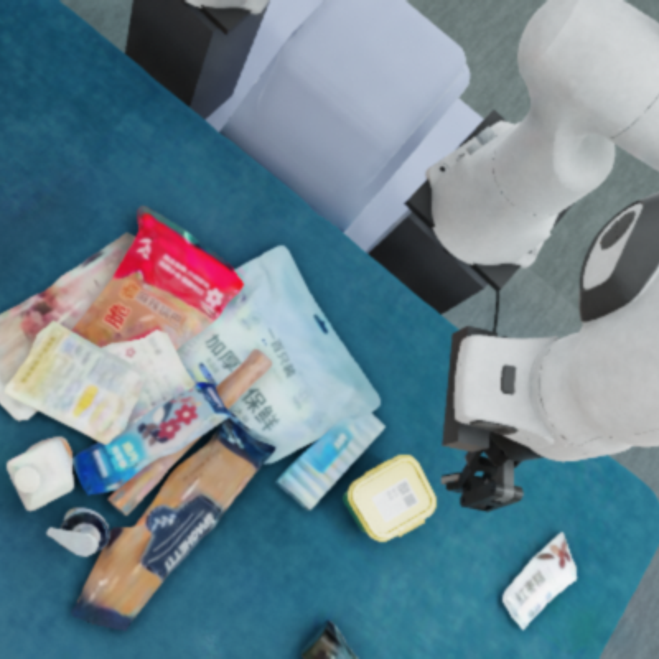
I'd like to know the width of the white patterned packet at (534,577).
4.7cm

